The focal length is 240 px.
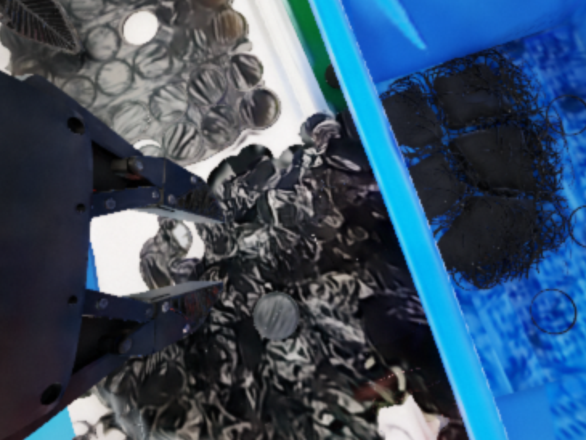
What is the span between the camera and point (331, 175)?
0.22 m

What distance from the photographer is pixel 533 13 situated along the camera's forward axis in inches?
8.06

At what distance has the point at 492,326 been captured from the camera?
193 millimetres

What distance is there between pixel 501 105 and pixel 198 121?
11.17 inches

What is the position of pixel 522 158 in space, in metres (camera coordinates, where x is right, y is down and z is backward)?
(0.205, -0.054, -0.200)

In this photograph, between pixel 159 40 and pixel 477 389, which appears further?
pixel 159 40

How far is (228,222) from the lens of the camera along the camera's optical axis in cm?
23.4

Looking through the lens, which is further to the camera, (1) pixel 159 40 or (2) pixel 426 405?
(1) pixel 159 40

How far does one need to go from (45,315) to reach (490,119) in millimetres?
289

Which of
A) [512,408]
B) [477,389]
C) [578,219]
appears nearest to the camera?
[477,389]

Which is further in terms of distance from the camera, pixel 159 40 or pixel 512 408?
pixel 159 40

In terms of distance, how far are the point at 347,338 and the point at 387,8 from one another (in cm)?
25.3

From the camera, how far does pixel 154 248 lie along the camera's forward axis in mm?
247

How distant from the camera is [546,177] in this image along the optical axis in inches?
7.97

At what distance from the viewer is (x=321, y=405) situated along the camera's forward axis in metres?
0.19

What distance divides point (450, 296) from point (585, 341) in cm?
21.1

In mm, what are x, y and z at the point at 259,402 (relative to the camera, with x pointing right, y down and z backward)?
(-25, 149, -195)

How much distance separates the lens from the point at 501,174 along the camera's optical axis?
0.650 ft

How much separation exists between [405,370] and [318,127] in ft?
0.74

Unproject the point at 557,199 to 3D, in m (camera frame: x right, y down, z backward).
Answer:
(0.238, -0.017, -0.197)

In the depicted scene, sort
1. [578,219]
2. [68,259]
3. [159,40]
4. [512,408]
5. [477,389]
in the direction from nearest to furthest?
[68,259], [477,389], [512,408], [578,219], [159,40]

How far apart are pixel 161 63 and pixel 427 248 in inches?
12.00

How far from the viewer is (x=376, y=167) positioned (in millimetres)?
116
